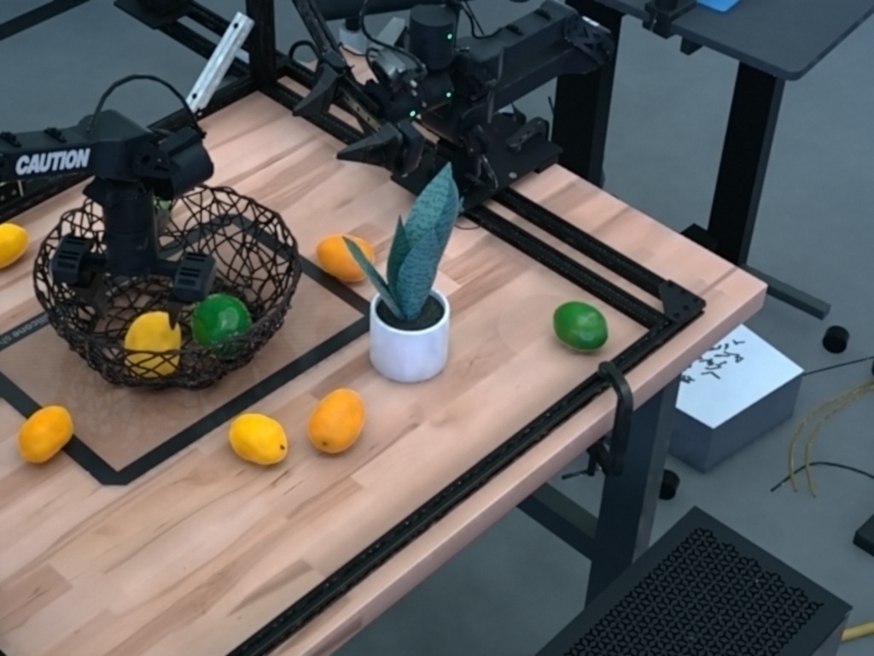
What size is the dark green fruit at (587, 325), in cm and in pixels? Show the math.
Actual size ≈ 6.7 cm
Edge pixels: (553, 325), (607, 325)
Apparent size = 607 - 553 = 54 px
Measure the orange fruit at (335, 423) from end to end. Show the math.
Actual size ≈ 7.7 cm
Edge pixels: (319, 448), (356, 393)
Apparent size = sqrt((356 - 319)^2 + (448 - 393)^2) = 66 px
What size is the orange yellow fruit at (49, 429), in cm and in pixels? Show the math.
Actual size ≈ 7.1 cm
Edge pixels: (21, 455), (68, 412)
Apparent size = sqrt((68 - 21)^2 + (455 - 412)^2) = 64 px
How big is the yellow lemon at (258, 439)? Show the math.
Actual size ≈ 6.2 cm
Edge pixels: (230, 439), (285, 439)
Apparent size = 285 - 230 = 55 px
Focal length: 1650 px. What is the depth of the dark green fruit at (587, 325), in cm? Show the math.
Distance = focal length * actual size / apparent size = 1650 * 6.7 / 54 = 204.7 cm
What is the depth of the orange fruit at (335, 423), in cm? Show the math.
Distance = focal length * actual size / apparent size = 1650 * 7.7 / 66 = 192.5 cm
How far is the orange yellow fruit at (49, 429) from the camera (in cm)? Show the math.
Distance = focal length * actual size / apparent size = 1650 * 7.1 / 64 = 183.0 cm
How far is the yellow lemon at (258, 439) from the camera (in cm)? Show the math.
Distance = focal length * actual size / apparent size = 1650 * 6.2 / 55 = 186.0 cm
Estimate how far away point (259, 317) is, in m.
2.008
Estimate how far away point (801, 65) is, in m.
2.255
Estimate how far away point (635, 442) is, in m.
2.265
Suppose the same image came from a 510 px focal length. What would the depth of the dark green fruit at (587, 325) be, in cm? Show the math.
Distance = focal length * actual size / apparent size = 510 * 6.7 / 54 = 63.3 cm
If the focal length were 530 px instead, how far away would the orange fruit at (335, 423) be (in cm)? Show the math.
Distance = focal length * actual size / apparent size = 530 * 7.7 / 66 = 61.8 cm
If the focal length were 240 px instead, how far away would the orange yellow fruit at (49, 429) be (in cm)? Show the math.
Distance = focal length * actual size / apparent size = 240 * 7.1 / 64 = 26.6 cm
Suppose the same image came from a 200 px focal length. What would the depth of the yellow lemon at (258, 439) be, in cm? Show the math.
Distance = focal length * actual size / apparent size = 200 * 6.2 / 55 = 22.5 cm
